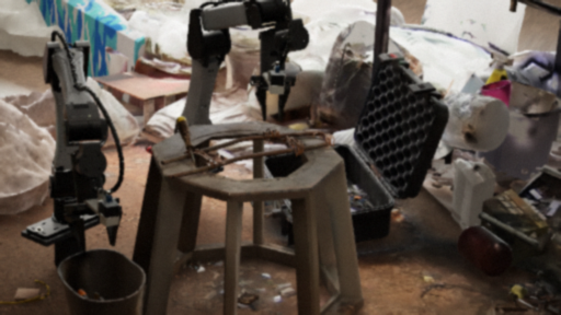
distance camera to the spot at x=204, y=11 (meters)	2.85
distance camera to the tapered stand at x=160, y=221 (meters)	2.49
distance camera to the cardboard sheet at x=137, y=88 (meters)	3.71
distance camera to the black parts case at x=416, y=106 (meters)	2.97
